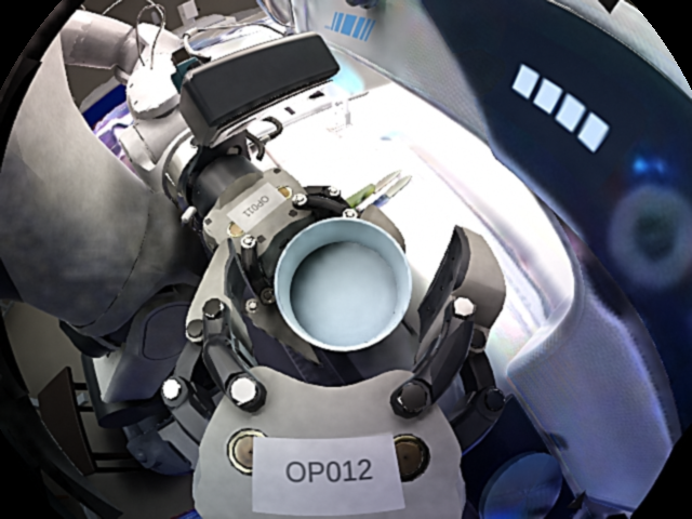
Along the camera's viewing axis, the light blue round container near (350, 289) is 6.2 in out.
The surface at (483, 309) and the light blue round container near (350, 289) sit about 3.4 in from each other.
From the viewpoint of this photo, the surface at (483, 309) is 3.2 in away.
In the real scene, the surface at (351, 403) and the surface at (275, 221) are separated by 4.8 in, point to point.
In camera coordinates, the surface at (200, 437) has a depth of 2.2 in.
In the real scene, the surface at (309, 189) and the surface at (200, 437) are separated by 6.3 in, point to point.
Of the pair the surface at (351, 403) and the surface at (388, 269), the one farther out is the surface at (388, 269).
